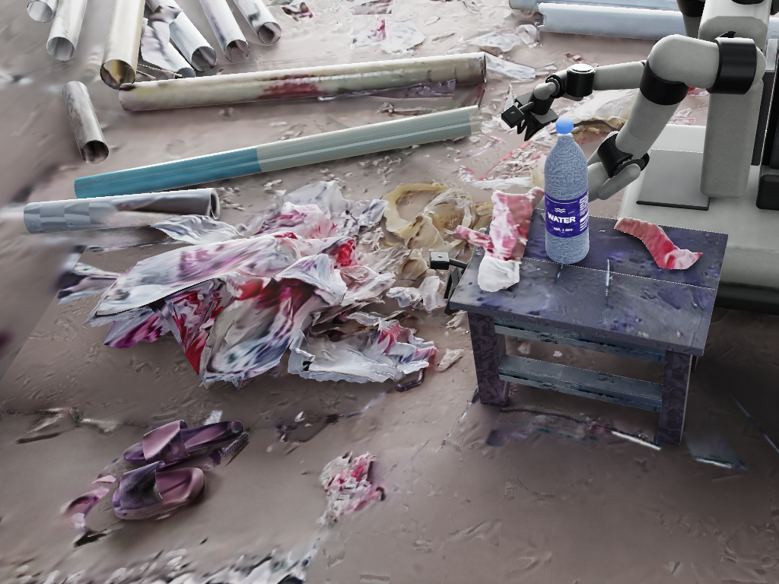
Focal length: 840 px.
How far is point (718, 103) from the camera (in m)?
1.61
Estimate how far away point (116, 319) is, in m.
1.99
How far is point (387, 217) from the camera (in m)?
2.21
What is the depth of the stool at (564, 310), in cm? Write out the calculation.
True span ~ 44.0 cm
Edges: (456, 287), (705, 340)
Span in the image = sqrt((705 - 456)**2 + (340 - 287)**2) = 255 px
Distance = focal length * true span / span in the image = 840 * 44.0 / 255 = 144.9 cm
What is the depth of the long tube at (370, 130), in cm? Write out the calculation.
True span ~ 65.9 cm
Edges: (257, 151), (481, 111)
Span in the image = sqrt((481 - 257)**2 + (151 - 111)**2) = 228 px
Distance = focal length * true span / span in the image = 840 * 65.9 / 228 = 242.8 cm
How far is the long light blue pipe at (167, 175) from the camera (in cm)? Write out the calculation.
True span ~ 55.7 cm
Edges: (75, 192), (257, 159)
Span in the image = sqrt((257 - 75)**2 + (192 - 159)**2) = 185 px
Distance = focal length * true span / span in the image = 840 * 55.7 / 185 = 252.9 cm
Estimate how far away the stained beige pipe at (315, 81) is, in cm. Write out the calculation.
True span ~ 123.7 cm
Edges: (119, 99), (486, 67)
Span in the image = sqrt((486 - 119)**2 + (99 - 67)**2) = 368 px
Distance = focal length * true span / span in the image = 840 * 123.7 / 368 = 282.4 cm
